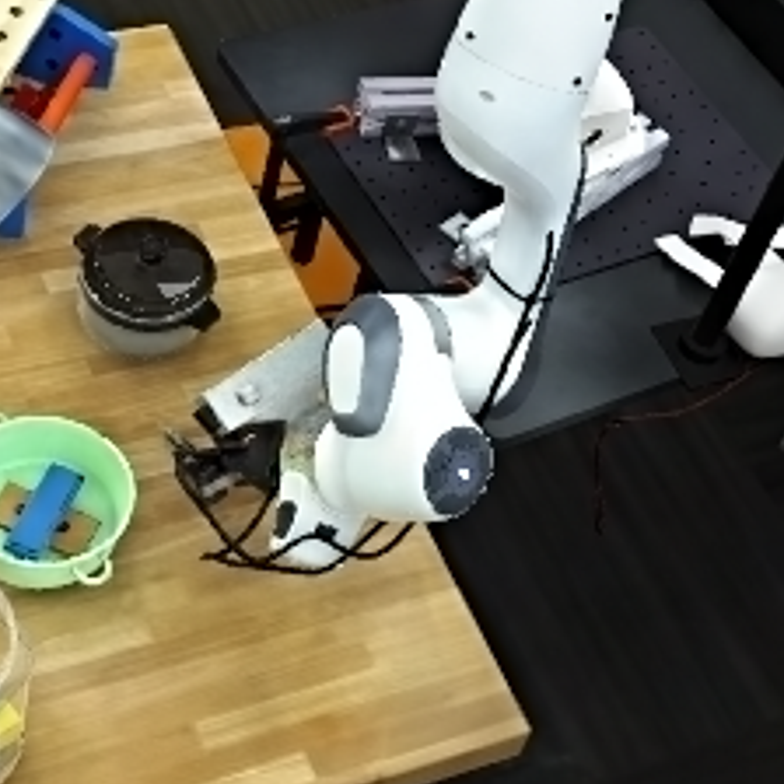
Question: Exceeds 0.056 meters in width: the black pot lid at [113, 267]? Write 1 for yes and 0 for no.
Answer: 1

